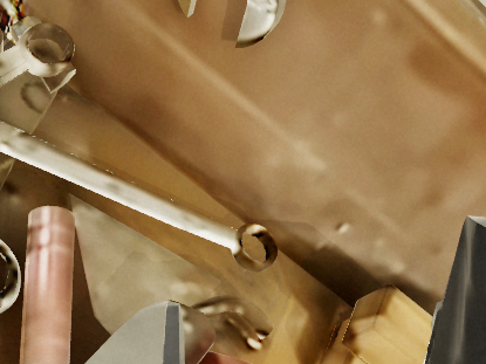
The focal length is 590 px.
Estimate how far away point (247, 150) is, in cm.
30.1
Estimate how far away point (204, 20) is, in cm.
26.1
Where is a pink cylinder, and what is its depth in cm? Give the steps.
Pixel: (54, 294)
Edge pixels: (23, 289), (72, 292)
Size in the image = sqrt((72 - 23)**2 + (292 - 289)**2) = 49 px
True size ~ 1.8 cm
Distance from the camera = focal length * true size / size in the image = 590 * 1.8 / 49 = 21.7 cm
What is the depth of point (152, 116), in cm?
30.8
